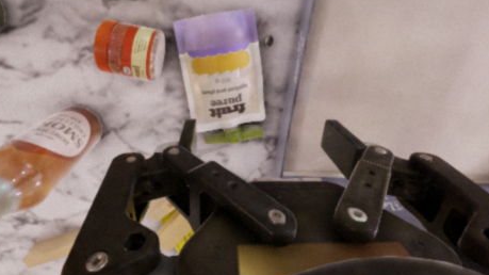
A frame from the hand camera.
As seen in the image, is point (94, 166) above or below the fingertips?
Point (94, 166) appears below the fingertips in the image.
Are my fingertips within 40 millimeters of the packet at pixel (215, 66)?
no
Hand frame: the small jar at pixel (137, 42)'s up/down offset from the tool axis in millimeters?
According to the wrist camera, the small jar at pixel (137, 42) sits relative to the claw's center line at 53 millimeters up.
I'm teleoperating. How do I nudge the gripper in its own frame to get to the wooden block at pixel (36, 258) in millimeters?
In the end effector's own frame, reaching the wooden block at pixel (36, 258) takes a move of 246 millimeters to the left, 197 millimeters down and 48 millimeters forward.
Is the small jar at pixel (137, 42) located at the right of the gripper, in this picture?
no
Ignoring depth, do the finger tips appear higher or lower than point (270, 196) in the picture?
In the picture, the finger tips appear higher than point (270, 196).
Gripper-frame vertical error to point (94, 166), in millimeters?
For the arm to point straight at point (94, 166), its up/down shift in the tool frame is 89 millimeters down.
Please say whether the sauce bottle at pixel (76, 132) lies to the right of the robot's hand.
no
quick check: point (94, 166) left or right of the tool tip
To bring the tool in line with point (94, 166), nudge it left.
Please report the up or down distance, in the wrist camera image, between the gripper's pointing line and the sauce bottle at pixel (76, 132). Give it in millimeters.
For the arm to point straight at the sauce bottle at pixel (76, 132), its up/down shift in the gripper's own frame is 23 millimeters down.
